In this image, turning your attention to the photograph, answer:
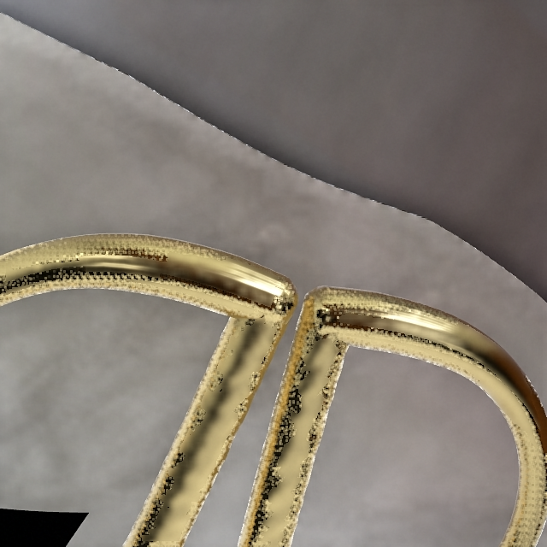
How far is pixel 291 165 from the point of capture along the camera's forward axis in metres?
0.131

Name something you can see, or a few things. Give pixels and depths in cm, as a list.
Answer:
- gold handled scissors (208, 437): 8.6 cm

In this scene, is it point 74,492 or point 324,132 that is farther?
point 74,492

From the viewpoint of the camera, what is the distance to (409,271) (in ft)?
0.453

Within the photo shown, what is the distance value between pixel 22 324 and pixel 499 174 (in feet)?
0.337

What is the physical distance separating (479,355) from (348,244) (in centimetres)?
5.3

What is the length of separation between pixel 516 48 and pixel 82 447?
123mm

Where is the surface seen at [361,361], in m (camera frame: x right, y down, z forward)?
(0.020, 0.020, 0.146)

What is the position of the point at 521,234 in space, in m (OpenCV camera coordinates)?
(0.054, -0.008, 0.142)

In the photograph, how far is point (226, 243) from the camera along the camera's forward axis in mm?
129

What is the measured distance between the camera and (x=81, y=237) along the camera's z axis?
0.077 m

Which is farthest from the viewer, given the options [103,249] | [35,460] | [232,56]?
[35,460]

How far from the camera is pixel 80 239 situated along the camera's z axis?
7.6cm

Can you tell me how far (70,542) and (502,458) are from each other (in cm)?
10.7

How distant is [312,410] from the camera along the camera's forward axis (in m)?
0.086

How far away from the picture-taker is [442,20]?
123mm

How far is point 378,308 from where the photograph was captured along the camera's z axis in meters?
0.082

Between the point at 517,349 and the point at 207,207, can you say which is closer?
the point at 207,207
